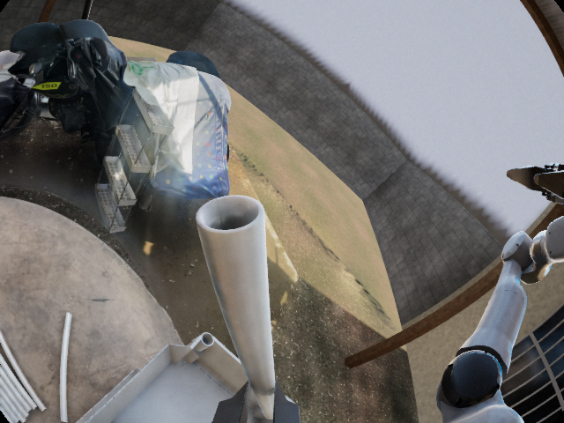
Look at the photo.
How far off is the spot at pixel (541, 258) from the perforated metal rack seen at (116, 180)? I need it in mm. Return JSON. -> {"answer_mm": 1734}
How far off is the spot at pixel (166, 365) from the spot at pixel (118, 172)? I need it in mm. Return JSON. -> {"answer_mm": 1327}
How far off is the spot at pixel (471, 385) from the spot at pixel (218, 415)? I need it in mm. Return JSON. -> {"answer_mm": 346}
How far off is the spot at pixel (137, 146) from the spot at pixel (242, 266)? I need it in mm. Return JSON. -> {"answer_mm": 1352}
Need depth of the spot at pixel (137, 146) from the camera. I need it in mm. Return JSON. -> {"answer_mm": 1095}
